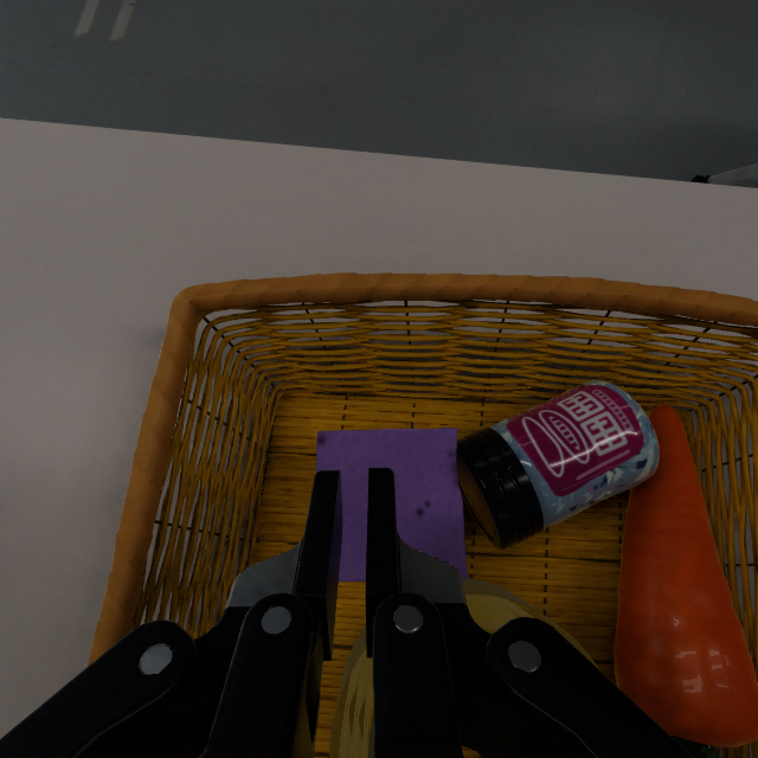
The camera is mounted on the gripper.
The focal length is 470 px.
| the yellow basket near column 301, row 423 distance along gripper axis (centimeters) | 11.6 |
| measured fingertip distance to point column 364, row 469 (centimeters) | 6.5 |
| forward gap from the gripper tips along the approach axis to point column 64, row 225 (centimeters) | 20.4 |
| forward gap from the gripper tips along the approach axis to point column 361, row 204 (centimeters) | 21.4 |
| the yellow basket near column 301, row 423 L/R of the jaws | left |
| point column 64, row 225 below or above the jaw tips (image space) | above |
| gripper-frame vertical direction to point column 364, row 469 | down |
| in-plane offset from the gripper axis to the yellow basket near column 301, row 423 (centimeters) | 3.5 left / 5.7 down |
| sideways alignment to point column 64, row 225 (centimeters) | 18.6 left |
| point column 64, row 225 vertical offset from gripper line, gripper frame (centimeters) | 2.8 up |
